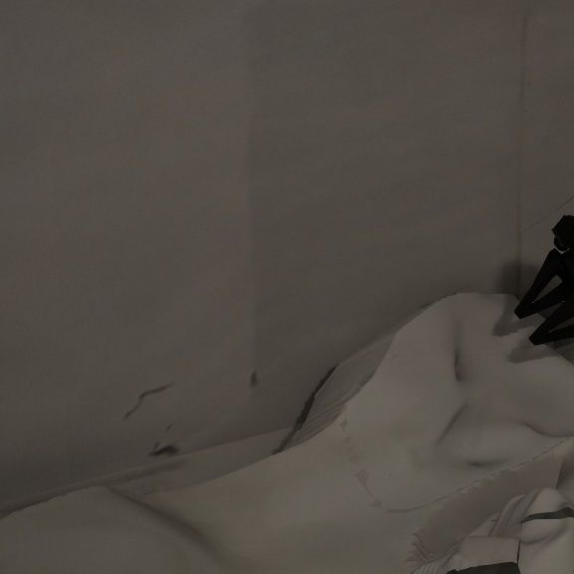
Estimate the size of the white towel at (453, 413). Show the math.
Physical size: about 25.3 cm
Opposite edges: (352, 452), (569, 369)
Apparent size = sqrt((569 - 352)^2 + (452 - 369)^2) = 232 px
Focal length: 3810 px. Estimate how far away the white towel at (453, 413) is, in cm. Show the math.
Depth = focal length * physical size / apparent size = 3810 * 25.3 / 232 = 415.5 cm
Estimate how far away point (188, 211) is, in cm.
391.7
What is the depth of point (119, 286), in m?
3.942
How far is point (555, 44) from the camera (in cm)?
398.2
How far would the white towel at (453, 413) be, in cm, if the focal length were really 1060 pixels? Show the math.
Depth = focal length * physical size / apparent size = 1060 * 25.3 / 232 = 115.6 cm
